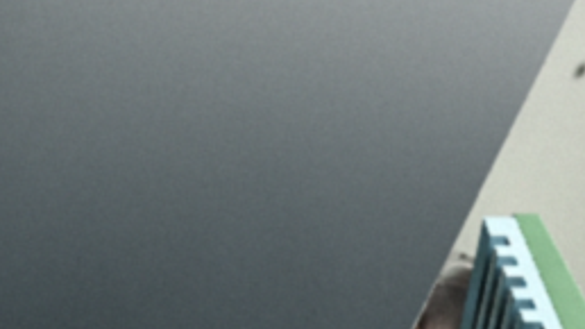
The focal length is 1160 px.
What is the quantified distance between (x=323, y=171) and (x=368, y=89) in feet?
0.05

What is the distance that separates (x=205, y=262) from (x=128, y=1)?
4.8cm

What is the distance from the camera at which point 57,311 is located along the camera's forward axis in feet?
0.63

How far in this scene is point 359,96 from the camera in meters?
0.20

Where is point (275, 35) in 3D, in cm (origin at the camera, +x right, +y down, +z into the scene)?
(-0.3, -2.1, 19.3)

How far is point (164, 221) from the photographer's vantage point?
7.66 inches

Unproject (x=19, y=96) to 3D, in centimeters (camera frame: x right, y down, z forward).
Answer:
(-4.3, -1.1, 17.8)

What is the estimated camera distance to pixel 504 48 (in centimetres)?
21.2

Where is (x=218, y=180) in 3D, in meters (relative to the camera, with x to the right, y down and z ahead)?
(-0.013, 0.003, 0.196)

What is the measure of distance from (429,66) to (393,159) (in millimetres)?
17

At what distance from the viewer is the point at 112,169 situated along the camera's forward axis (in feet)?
0.62

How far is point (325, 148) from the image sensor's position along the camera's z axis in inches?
8.00

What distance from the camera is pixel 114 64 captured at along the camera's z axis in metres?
0.18

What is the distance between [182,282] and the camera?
0.653 feet

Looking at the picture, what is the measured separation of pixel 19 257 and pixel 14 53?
0.03 m

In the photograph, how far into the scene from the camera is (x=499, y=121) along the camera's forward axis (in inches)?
8.51
